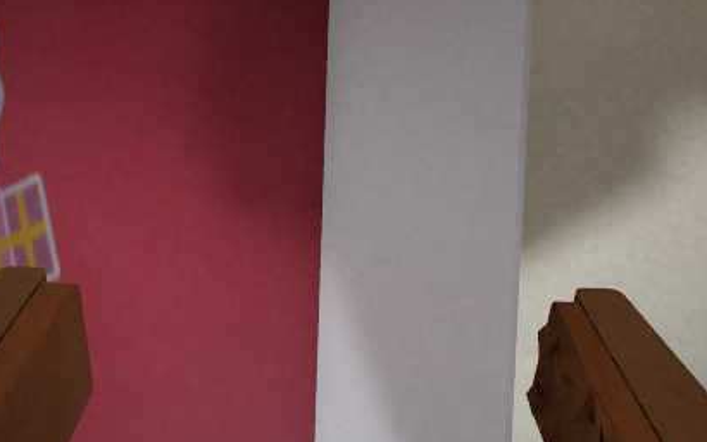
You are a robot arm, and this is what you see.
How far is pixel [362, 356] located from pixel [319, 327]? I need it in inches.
0.6 in.
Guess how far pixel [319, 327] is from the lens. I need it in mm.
88 mm.
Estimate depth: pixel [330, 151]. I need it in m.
0.085 m.
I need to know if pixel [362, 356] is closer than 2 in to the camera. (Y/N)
N.
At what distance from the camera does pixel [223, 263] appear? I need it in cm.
9.4 cm.
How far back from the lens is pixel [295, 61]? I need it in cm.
8.9 cm.
